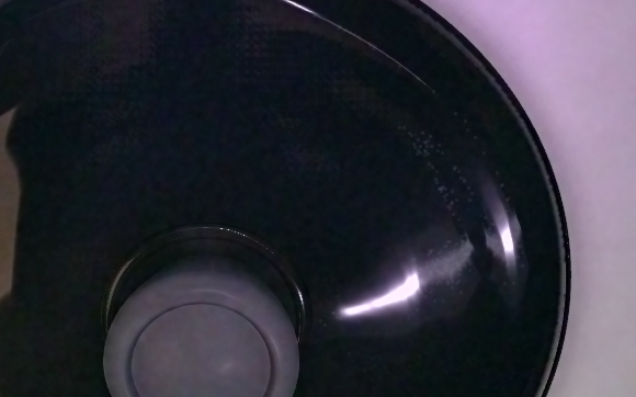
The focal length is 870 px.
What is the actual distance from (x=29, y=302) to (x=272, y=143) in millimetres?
44

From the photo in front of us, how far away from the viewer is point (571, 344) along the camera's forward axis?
151 millimetres

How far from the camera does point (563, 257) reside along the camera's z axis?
139 millimetres

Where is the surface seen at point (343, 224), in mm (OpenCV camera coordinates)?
(4, 4, 130)

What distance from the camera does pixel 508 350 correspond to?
139mm

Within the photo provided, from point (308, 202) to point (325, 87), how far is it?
1.7cm

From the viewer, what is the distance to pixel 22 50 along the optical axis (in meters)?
0.119

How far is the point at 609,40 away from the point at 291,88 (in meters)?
0.051

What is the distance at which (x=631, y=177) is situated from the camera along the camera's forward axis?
143 millimetres

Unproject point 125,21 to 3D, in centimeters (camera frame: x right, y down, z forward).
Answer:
(-2.7, -2.5, 11.8)

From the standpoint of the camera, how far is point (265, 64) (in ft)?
0.400

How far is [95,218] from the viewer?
0.415ft

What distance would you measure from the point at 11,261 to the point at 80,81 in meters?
0.029

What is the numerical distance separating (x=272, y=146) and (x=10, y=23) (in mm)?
41

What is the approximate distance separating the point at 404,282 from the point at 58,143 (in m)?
0.056

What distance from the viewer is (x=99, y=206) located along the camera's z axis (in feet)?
0.413

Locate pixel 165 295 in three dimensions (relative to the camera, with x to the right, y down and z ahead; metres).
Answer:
(-0.020, 0.013, 0.114)

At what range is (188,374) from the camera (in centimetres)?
11.7
